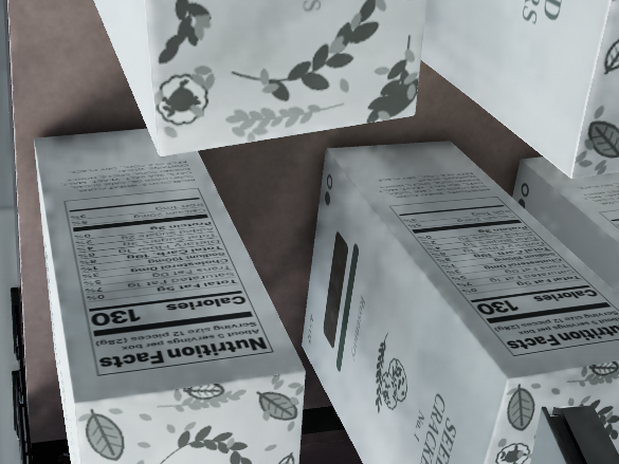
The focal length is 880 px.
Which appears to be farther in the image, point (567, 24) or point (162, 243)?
point (162, 243)

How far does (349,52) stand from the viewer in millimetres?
208

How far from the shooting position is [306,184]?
433mm

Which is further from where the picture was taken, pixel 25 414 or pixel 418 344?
pixel 25 414

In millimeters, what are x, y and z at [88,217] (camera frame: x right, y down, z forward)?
(-81, -5, 320)

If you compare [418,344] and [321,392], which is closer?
[418,344]

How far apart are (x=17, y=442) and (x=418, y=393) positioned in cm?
32.9

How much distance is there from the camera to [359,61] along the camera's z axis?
0.689ft

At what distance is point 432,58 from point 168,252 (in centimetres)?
11.8

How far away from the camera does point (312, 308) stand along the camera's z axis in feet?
1.51

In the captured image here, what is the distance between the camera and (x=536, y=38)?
257mm

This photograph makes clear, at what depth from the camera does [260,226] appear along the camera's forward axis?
43.7cm

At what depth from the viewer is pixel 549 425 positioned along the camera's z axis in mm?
128

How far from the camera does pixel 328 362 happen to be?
0.45 meters

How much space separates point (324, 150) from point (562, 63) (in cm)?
19.0

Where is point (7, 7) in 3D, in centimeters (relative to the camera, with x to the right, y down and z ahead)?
(-12.2, -9.0, 34.9)

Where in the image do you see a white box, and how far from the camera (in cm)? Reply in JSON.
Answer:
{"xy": [183, 398], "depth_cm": 24.6}

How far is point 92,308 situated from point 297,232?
0.609 feet
